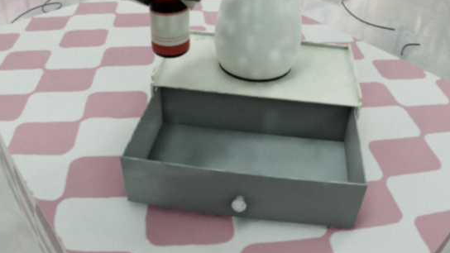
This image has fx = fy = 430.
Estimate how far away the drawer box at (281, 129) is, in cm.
47.3
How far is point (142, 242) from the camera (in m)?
0.380
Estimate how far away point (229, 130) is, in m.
0.525
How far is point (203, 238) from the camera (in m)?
0.391
